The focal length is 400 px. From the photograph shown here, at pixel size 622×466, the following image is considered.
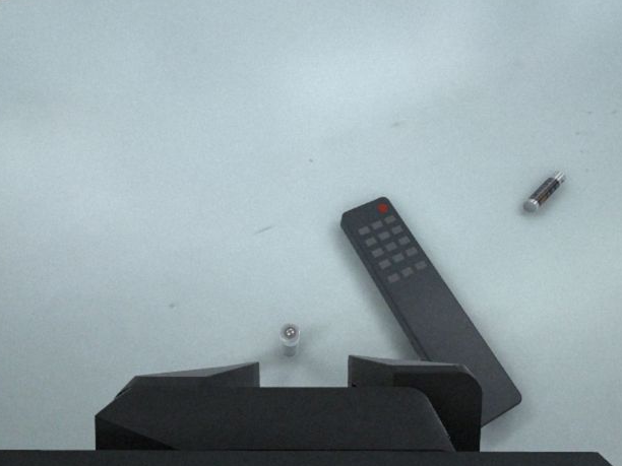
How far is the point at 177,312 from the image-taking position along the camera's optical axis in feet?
0.826

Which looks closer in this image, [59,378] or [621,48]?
[59,378]

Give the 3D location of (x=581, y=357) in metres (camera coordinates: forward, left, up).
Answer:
(0.253, -0.171, -0.079)

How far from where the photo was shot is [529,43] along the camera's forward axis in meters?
0.396

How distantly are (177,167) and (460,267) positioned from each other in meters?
0.219

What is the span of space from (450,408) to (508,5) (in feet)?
1.537

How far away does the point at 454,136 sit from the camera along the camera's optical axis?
33.3 centimetres

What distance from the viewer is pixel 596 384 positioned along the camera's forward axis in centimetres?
24.6

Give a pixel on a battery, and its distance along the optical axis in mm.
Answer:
(556, 177), 307 mm

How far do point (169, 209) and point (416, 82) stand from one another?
241 millimetres

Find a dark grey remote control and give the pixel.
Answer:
[452,342]

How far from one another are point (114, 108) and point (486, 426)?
0.351m

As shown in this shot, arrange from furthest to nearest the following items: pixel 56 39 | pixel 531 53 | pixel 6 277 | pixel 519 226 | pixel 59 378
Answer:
pixel 531 53 > pixel 56 39 > pixel 519 226 > pixel 6 277 > pixel 59 378

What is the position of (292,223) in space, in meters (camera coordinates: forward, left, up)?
(0.286, 0.013, 0.007)

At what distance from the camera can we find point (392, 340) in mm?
251

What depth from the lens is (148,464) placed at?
64mm

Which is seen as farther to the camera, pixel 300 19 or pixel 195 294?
pixel 300 19

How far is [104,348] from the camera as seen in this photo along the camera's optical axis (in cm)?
23.9

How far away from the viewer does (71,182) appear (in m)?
0.291
